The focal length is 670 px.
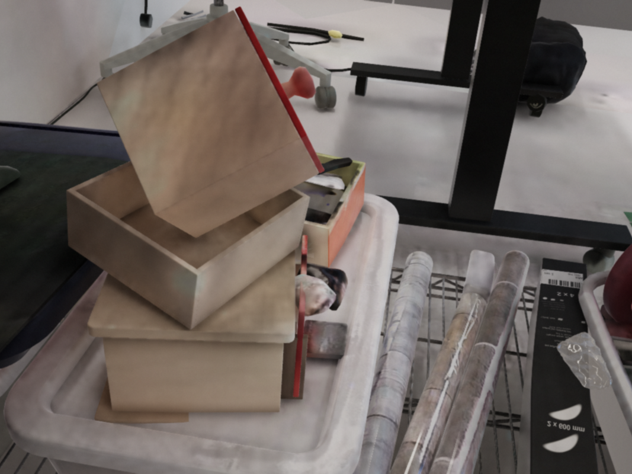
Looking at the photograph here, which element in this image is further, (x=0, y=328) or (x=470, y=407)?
(x=470, y=407)

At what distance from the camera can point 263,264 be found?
55.1 centimetres

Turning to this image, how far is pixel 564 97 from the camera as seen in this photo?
1995 mm

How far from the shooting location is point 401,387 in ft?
2.47

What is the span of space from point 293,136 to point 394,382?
0.38m

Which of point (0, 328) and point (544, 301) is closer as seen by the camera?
point (0, 328)

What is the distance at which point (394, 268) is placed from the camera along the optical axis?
3.401 feet

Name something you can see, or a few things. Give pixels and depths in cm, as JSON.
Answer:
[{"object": "wooden box", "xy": [200, 140], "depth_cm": 48.0}]

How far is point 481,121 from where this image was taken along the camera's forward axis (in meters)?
1.17

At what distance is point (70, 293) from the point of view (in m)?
0.55

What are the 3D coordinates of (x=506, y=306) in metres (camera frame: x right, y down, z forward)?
(0.256, 0.093, 0.888)

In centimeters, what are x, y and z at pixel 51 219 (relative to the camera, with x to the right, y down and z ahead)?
(-24.8, -1.6, 63.2)

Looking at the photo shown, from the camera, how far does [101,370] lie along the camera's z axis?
59.9 cm

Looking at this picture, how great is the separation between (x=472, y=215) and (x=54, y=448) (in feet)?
3.02

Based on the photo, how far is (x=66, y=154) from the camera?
76.4 centimetres

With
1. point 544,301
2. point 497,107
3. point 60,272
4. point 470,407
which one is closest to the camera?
point 60,272

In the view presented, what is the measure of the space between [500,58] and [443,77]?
2.803 ft

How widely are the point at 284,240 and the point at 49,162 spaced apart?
335 millimetres
